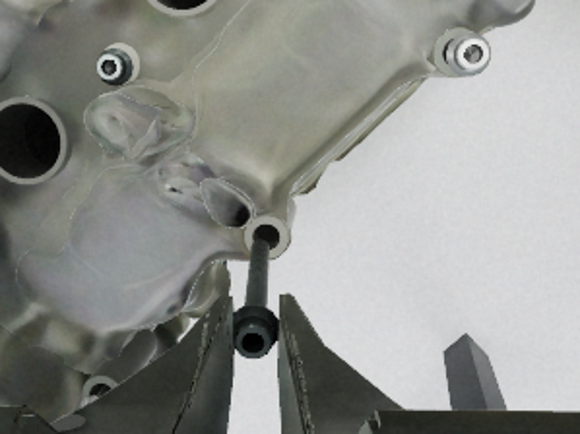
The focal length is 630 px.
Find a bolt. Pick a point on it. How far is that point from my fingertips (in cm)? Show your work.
Where the fingertips would meet: at (254, 288), depth ≈ 14.2 cm
Bolt: at (472, 61), depth ≈ 17.3 cm
Ahead = object depth - fingertip depth = 17.3 - 14.2 = 3.1 cm
Right of the fingertips ≈ 6.0 cm
Down from the fingertips ≈ -5.8 cm
Total distance = √(ahead² + right² + down²) = √(3.1² + 6.0² + (-5.8)²) = 8.9 cm
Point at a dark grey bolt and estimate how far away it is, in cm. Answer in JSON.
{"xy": [264, 328], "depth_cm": 13.8}
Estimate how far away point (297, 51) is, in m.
0.187
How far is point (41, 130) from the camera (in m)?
0.259
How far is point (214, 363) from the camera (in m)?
0.109
